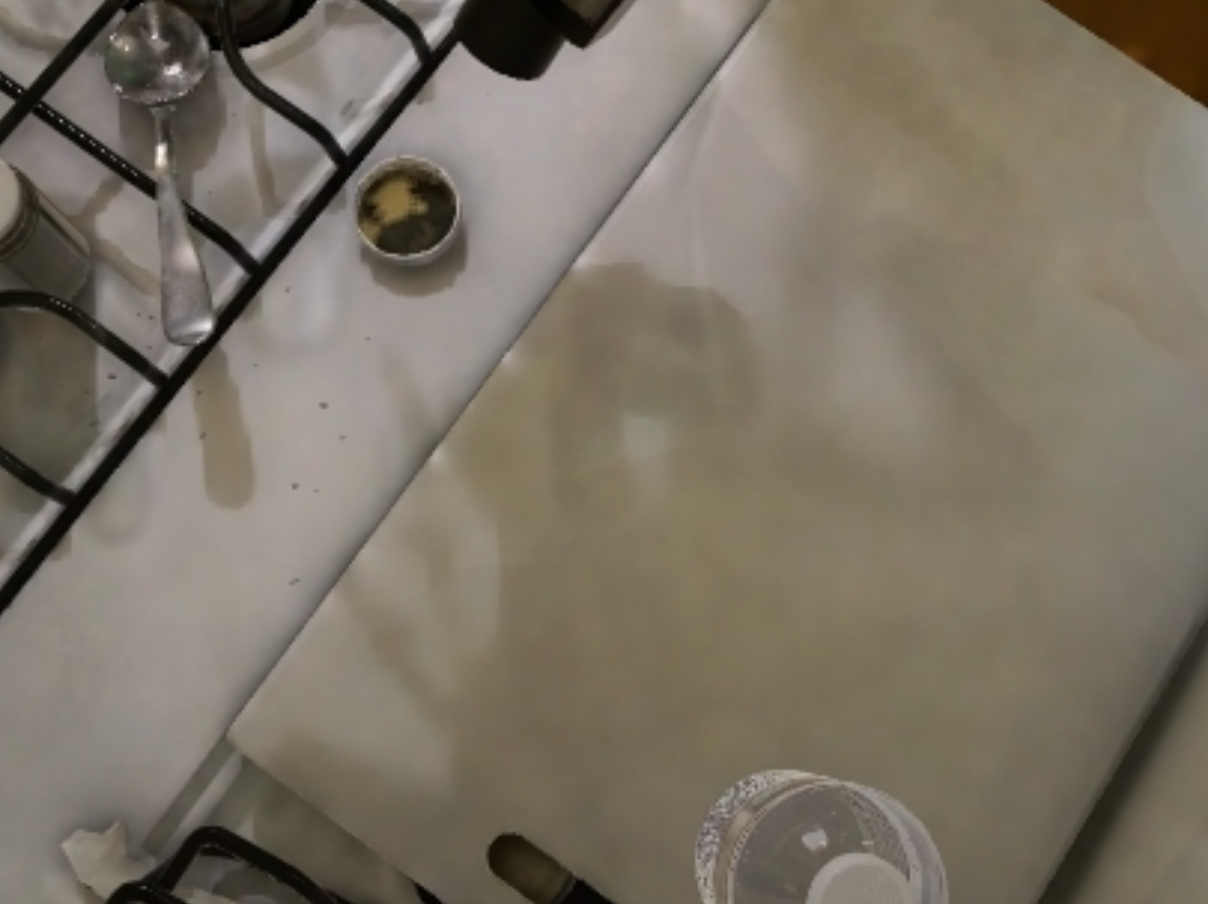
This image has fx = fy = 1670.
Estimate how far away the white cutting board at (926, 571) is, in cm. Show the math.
True span: about 28.7 cm
Opposite edges: (552, 295), (1139, 729)
Apparent span = sqrt((1139 - 552)^2 + (729 - 295)^2) = 730 px
Distance = focal length * true span / apparent span = 1670 * 28.7 / 730 = 65.7 cm
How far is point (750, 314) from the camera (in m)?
0.681
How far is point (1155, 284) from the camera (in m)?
0.695
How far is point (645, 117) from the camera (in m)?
0.714
